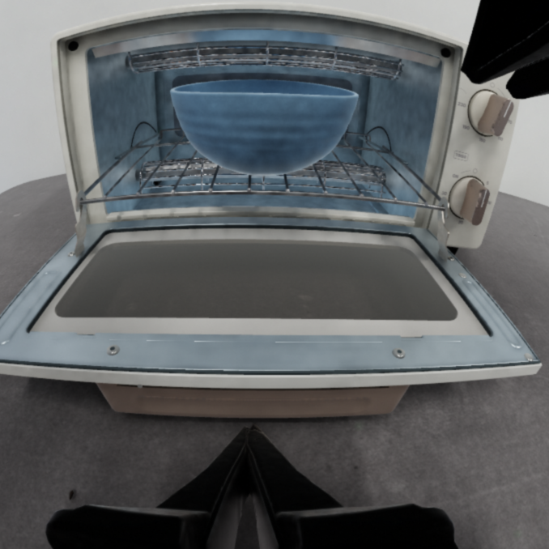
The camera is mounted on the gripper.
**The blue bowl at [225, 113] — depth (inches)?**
About 6.1 inches from the camera.

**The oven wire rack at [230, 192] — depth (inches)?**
About 7.6 inches from the camera.

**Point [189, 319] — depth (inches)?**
About 5.8 inches from the camera.

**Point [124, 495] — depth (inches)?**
About 4.2 inches from the camera.

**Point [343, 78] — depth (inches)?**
About 14.4 inches from the camera.

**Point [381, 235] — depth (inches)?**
About 9.6 inches from the camera.

